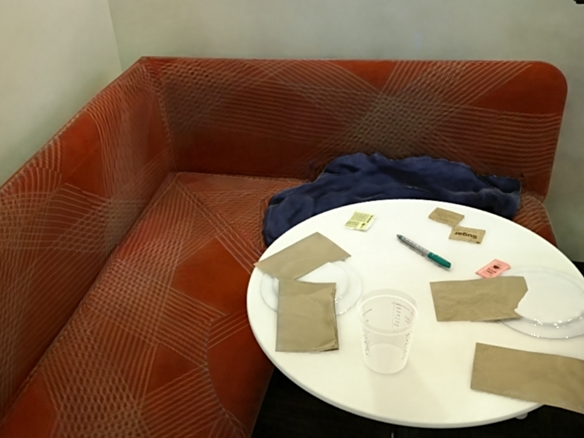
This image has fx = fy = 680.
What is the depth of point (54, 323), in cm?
165.1
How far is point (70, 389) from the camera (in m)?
1.504
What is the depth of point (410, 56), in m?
2.010
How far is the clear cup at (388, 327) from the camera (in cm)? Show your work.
Actual size ≈ 13.3 cm
Opposite edges: (388, 288), (388, 373)
Size in pixels = 373 − 288 = 85 px
Distance from the camera = focal length × actual size ÷ size in pixels = 680 × 13.3 ÷ 85 = 106.4 cm
